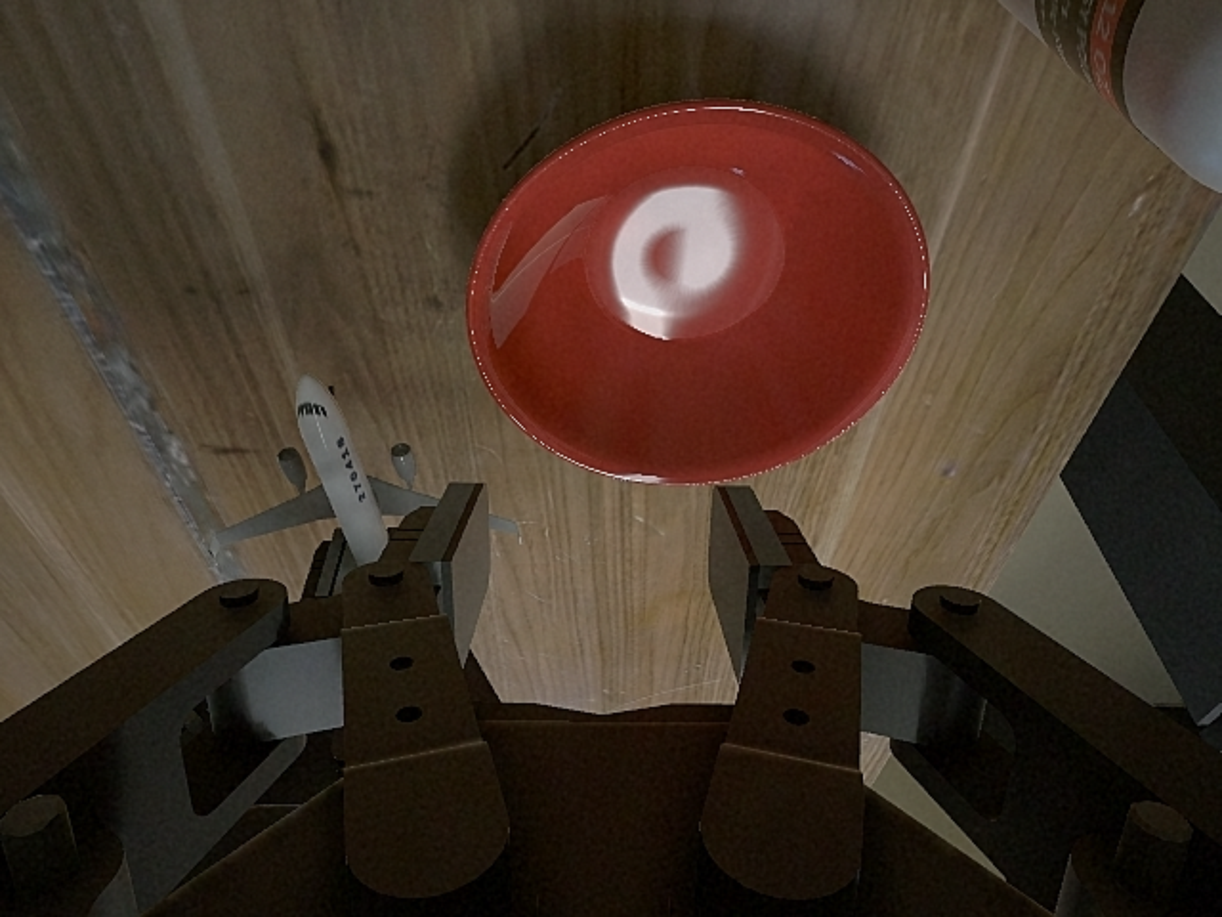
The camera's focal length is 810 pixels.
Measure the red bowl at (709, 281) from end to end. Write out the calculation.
Actual size ≈ 16.2 cm
Opposite edges: (465, 292), (929, 292)
Size in pixels = 929 - 465 = 464 px
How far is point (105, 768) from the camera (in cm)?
8.2
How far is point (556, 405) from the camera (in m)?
0.335
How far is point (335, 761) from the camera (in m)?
0.268
